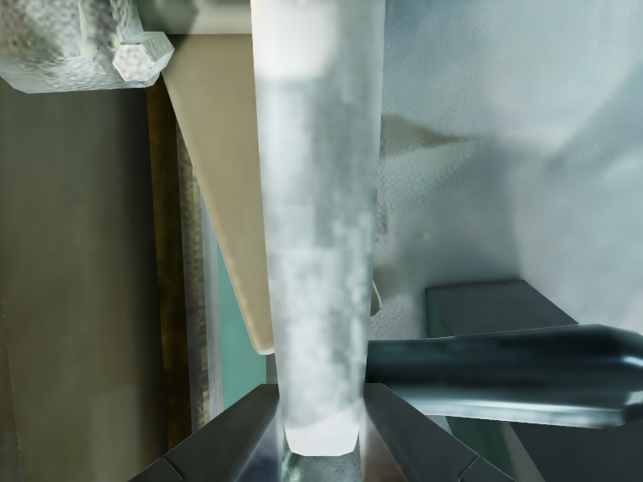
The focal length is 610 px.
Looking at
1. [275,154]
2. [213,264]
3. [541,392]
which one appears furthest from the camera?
[213,264]

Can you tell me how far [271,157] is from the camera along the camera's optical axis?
69 mm

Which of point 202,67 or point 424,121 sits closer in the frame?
point 202,67

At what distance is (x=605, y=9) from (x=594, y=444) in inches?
23.61

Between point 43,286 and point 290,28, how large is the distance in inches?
6.78

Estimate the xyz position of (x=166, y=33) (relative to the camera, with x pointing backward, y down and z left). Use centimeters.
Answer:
(-17.8, -6.1, 4.6)

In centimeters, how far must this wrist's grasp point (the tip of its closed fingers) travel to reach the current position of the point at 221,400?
24.4

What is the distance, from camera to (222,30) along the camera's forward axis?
0.582ft

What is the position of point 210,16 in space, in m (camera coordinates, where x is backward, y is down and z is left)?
(-0.174, -0.064, 0.032)

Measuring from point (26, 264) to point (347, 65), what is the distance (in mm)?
163

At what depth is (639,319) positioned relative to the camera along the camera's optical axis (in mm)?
880

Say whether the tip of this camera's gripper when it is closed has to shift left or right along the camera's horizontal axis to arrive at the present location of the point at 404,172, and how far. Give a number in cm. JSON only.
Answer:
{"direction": "right", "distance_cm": 11.5}

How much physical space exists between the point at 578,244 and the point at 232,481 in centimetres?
87.0

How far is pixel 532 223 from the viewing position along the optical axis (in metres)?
0.849

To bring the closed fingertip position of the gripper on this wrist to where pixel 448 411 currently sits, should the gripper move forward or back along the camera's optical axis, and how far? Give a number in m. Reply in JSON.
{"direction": "forward", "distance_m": 0.040}

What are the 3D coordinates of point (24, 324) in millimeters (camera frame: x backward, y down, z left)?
(-191, 26, 93)

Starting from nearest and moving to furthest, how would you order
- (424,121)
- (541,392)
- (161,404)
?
(541,392) → (161,404) → (424,121)

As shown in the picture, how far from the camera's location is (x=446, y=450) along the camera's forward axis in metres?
0.078

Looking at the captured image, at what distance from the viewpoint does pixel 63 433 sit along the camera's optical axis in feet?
0.719

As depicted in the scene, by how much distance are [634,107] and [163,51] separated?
0.814 metres

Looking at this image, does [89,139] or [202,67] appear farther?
[89,139]

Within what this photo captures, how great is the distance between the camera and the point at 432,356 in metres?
0.151

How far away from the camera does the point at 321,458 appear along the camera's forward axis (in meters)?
0.920

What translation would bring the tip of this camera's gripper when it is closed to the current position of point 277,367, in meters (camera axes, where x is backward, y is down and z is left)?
(0.018, -0.012, 0.006)

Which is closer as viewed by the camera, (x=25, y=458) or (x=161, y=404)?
(x=25, y=458)

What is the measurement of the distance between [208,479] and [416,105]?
0.789 meters

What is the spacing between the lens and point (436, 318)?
2.579 feet
